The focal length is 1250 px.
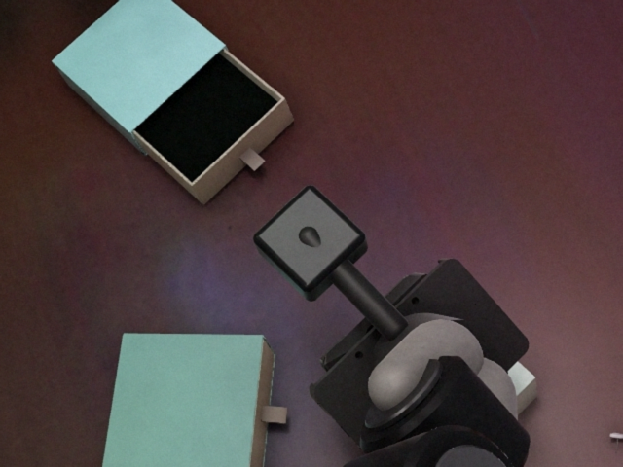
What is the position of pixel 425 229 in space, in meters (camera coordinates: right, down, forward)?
(0.076, -0.003, 0.828)

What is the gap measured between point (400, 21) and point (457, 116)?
91 millimetres

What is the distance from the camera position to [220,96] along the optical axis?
88.0 centimetres

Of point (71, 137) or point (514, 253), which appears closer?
point (514, 253)

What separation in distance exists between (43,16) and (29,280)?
225 millimetres

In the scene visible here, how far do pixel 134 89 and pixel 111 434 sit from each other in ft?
0.821

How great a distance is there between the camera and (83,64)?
0.898 m

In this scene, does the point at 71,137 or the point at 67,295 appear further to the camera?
the point at 71,137

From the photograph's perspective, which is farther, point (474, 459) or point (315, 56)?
point (315, 56)

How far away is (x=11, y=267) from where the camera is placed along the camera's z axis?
880 millimetres

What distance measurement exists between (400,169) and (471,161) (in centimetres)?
4.8

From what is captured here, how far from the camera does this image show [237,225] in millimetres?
858

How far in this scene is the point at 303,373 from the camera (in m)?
0.802

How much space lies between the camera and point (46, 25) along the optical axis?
0.966 m

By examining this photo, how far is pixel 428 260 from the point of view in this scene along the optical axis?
0.818 m

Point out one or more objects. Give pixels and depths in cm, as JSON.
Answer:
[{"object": "light blue jewelry box", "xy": [134, 41], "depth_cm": 89.8}]

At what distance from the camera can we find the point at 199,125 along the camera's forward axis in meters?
0.874

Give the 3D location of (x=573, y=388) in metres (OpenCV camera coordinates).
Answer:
(0.160, 0.095, 0.762)
